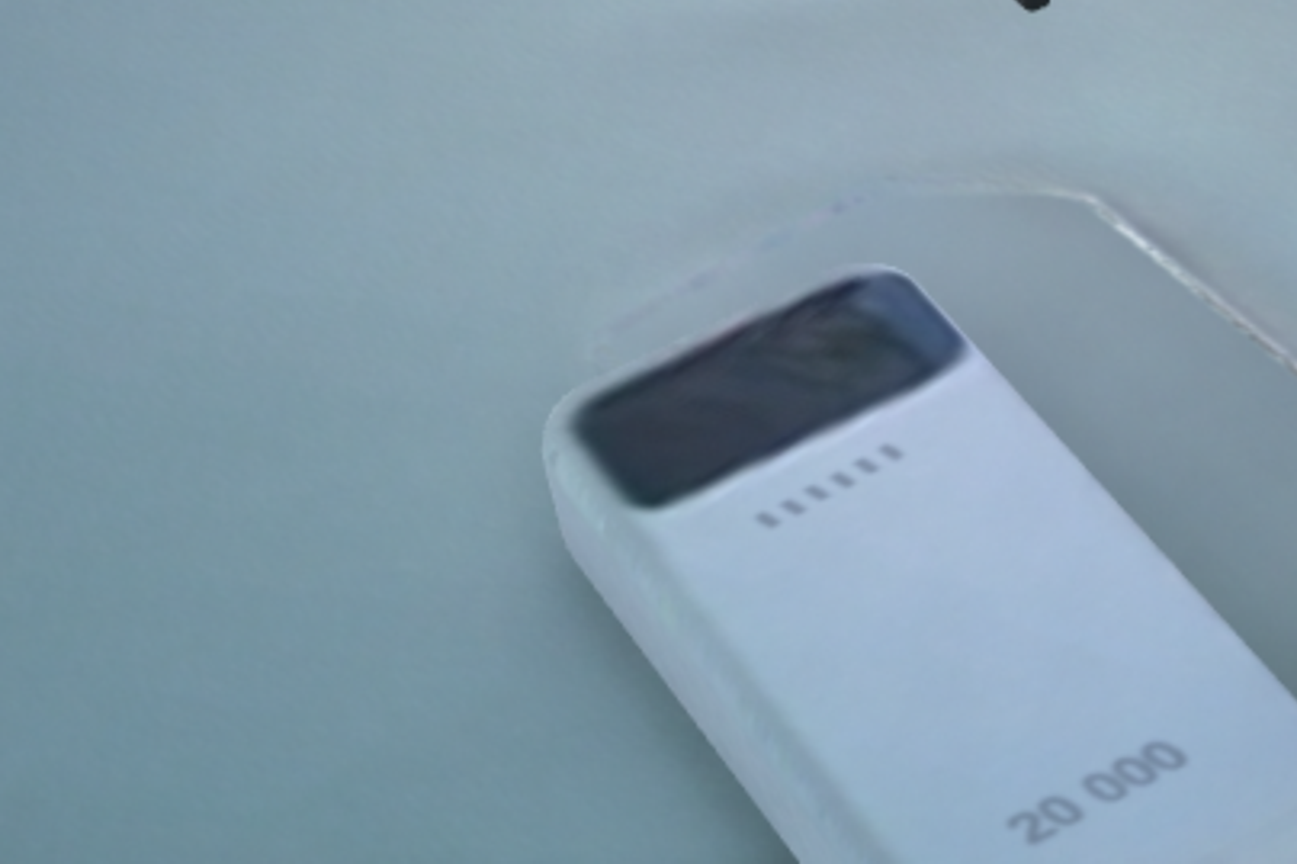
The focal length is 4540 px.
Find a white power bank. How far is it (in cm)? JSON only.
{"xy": [772, 579], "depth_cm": 70.5}
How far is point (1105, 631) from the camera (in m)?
0.689
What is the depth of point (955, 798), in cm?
66.5
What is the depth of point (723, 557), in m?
0.710
